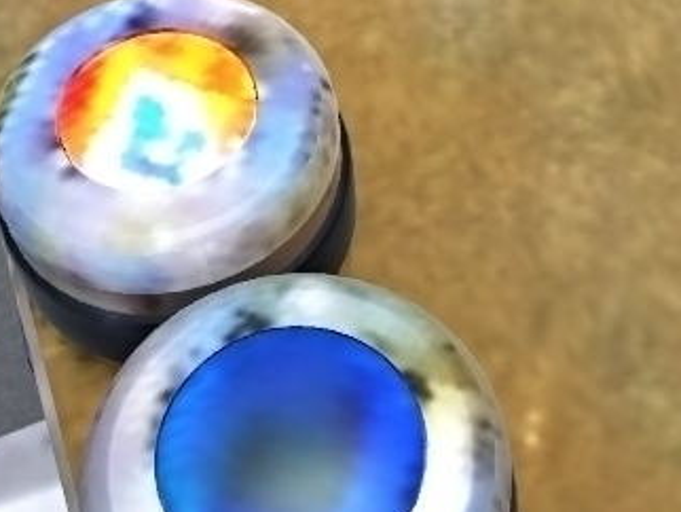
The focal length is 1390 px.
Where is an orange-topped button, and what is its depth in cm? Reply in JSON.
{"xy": [288, 187], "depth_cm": 25.2}
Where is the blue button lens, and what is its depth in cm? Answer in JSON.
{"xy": [252, 453], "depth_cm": 21.6}
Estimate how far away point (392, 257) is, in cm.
28.6
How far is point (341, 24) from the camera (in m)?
0.32
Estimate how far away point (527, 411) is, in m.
0.26
